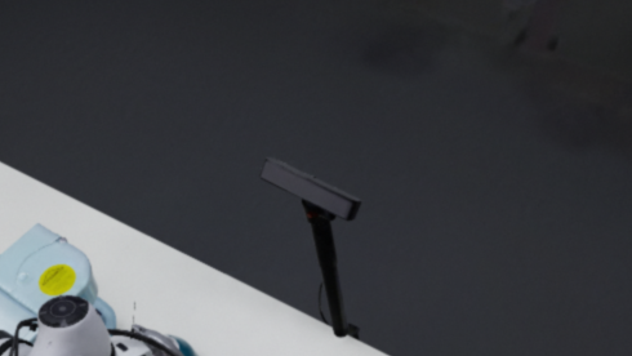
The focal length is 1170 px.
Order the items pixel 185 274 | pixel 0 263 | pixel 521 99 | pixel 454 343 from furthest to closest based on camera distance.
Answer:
pixel 521 99 > pixel 454 343 > pixel 185 274 > pixel 0 263

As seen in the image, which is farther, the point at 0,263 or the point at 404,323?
the point at 404,323

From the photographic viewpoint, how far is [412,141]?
338.8 centimetres

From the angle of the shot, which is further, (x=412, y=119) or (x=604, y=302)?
(x=412, y=119)

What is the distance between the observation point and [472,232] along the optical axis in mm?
3142

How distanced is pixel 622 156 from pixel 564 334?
609mm

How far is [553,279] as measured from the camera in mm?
3009

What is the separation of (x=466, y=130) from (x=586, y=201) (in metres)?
0.423

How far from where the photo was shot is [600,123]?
3.331 metres

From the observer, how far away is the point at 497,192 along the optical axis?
3.220 metres

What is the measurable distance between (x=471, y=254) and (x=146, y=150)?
41.50 inches

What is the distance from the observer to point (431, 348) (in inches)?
115.13

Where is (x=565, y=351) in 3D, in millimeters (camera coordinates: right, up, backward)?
(612, -426, -2866)

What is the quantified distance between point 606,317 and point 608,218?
0.316 meters

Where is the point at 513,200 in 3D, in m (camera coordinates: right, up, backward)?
(0.540, -0.062, -3.194)

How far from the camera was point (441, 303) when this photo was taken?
9.869 feet

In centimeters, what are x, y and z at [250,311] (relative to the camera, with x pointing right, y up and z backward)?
(-11.9, -24.5, -213.9)

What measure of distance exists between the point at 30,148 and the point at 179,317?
5.279 ft

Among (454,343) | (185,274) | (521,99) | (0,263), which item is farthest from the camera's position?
(521,99)

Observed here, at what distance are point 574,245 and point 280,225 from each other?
2.626 ft

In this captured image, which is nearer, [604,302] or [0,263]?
[0,263]

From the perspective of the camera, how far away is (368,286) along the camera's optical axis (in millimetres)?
3075

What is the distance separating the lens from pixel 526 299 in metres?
2.979
